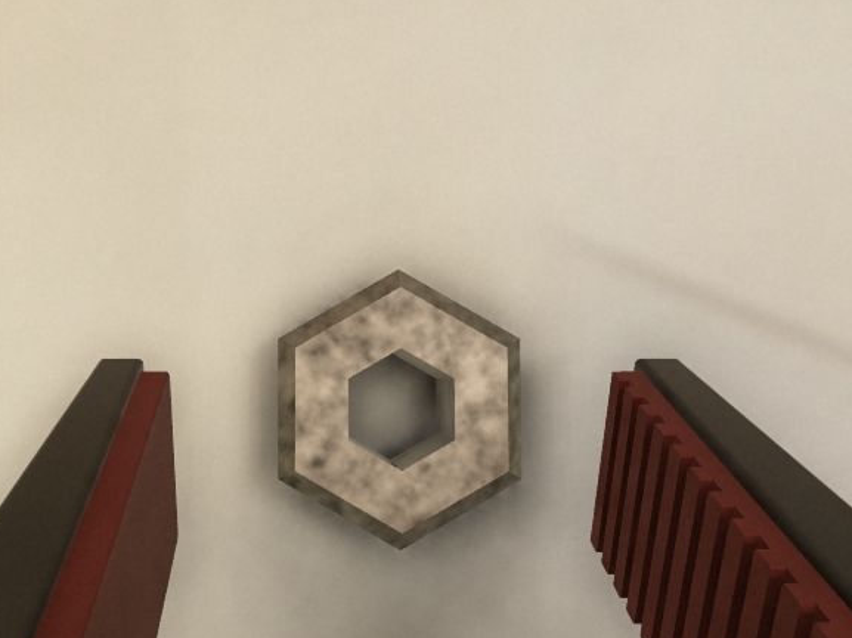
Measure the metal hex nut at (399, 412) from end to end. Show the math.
Real size: about 3.5 cm
Endpoints: (399, 270), (399, 550)
Size in pixels = 550 - 270 = 280 px
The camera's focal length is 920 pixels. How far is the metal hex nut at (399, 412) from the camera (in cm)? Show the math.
Distance from the camera = focal length * real size / size in pixels = 920 * 3.5 / 280 = 11.5 cm
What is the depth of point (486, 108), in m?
0.131
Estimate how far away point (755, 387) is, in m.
0.128
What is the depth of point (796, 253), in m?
0.130
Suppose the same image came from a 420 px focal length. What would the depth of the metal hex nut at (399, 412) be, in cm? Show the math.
Distance from the camera = focal length * real size / size in pixels = 420 * 3.5 / 280 = 5.2 cm
